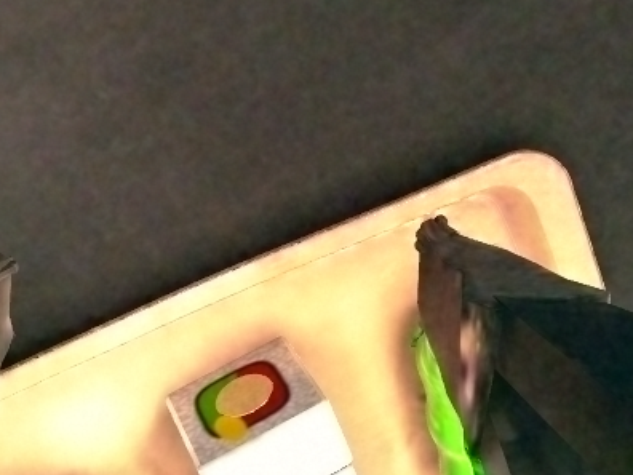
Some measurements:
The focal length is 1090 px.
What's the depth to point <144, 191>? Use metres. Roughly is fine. 0.28 m
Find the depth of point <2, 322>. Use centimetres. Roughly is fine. 14 cm
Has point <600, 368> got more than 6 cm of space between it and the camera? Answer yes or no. yes
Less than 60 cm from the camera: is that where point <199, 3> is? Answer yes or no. yes
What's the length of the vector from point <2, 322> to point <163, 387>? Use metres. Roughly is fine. 0.16 m
